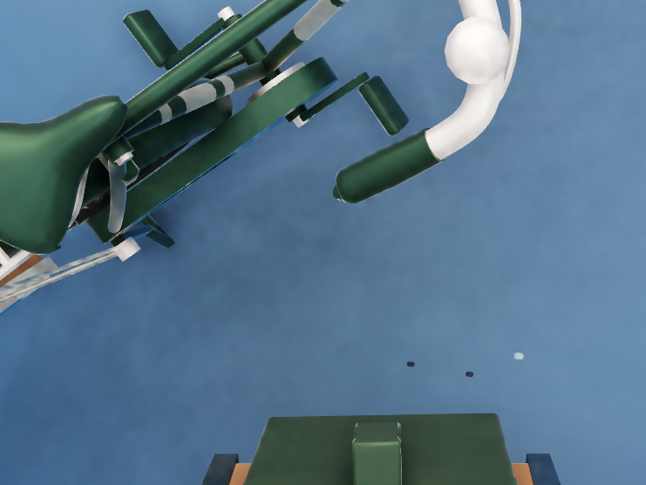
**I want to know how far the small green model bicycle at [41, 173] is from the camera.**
9.3 centimetres

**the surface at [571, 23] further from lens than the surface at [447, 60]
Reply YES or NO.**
YES

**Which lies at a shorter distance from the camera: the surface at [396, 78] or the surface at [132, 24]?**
the surface at [132, 24]

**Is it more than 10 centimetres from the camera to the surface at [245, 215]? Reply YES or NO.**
YES

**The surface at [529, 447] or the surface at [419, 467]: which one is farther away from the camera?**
the surface at [529, 447]

